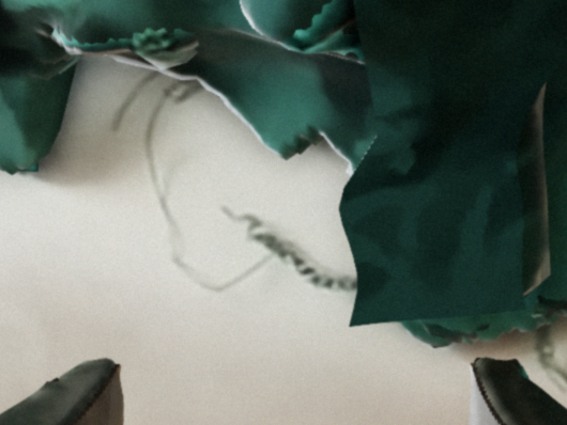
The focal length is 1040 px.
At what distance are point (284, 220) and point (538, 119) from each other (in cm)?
6.2

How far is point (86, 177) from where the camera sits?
8.58 inches

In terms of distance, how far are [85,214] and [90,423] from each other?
0.12 metres

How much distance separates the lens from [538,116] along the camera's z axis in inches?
6.79

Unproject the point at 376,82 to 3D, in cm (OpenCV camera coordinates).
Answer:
(1.4, -2.0, 16.1)

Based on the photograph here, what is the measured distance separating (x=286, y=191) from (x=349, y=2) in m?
0.07

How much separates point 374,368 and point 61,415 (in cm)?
13.0

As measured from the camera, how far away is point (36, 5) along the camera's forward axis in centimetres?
17.8

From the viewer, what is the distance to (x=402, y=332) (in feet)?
0.70

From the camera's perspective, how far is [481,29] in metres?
0.16

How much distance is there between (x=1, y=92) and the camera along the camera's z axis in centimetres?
20.2

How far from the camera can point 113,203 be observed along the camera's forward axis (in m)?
0.22

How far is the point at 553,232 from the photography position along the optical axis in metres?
0.19

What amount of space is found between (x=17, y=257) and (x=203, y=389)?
4.8 centimetres

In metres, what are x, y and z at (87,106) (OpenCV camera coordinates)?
(-0.040, -0.022, 0.215)

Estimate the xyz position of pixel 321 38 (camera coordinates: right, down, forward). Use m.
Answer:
(0.005, -0.025, 0.150)

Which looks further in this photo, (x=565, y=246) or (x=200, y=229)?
(x=200, y=229)

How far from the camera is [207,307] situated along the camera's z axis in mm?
219
